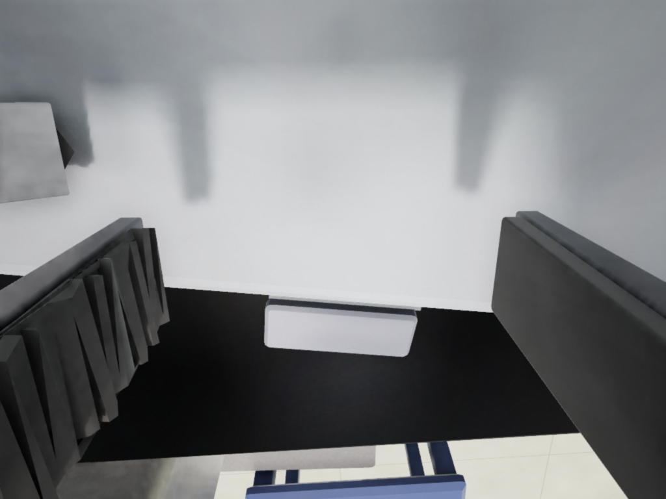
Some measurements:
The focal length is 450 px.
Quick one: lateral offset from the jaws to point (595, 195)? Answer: Right: 7.2 cm
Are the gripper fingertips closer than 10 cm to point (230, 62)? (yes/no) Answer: Yes
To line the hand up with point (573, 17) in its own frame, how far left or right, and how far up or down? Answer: Right: 6.2 cm / up: 4.7 cm
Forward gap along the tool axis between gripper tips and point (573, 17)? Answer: Approx. 4.7 cm
